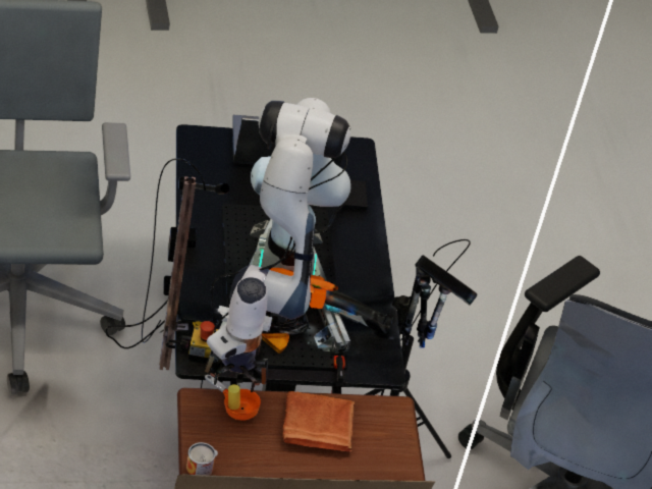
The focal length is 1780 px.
[INFO] 3D distance between the orange folded towel at column 329, row 423 and pixel column 73, row 51: 1.49 metres
[INFO] lens-to-yellow orange wedge tray at column 276, row 339 distance: 4.68 metres
[INFO] front-most of the orange toy frying pan at column 252, row 403, the chair at column 62, row 201: the orange toy frying pan
[INFO] the orange folded towel at column 329, row 423 z distance from camera: 4.43 metres
[INFO] pixel column 445, row 295 observed depth: 4.60 metres
